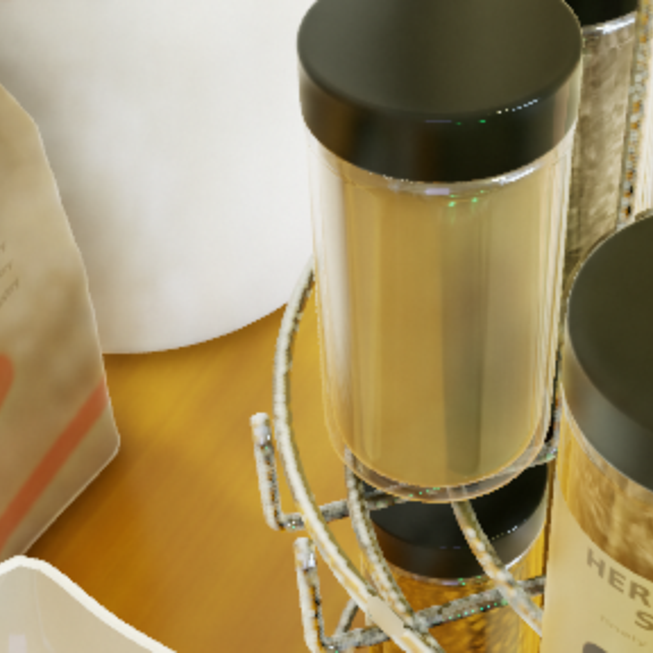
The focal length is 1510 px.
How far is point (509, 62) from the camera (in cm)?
22.5
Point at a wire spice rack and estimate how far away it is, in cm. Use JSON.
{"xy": [391, 613], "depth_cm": 23.2}
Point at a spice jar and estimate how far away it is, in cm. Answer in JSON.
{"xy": [441, 375], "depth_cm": 25.2}
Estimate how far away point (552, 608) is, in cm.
22.6
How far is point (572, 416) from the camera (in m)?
0.19
